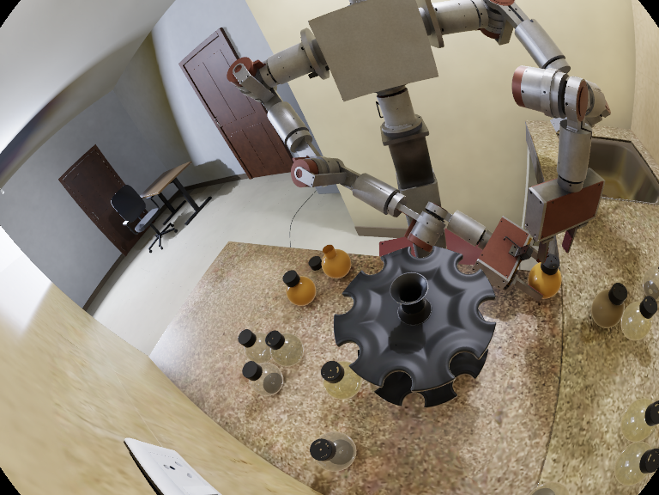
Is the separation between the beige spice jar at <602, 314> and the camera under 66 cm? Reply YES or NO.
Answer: YES.
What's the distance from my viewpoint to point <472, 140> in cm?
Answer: 117.9 cm.
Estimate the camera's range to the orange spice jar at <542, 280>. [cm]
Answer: 43.8 cm.
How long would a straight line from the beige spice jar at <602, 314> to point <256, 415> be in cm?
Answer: 79.4 cm.
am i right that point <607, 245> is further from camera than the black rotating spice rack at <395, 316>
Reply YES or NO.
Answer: YES.
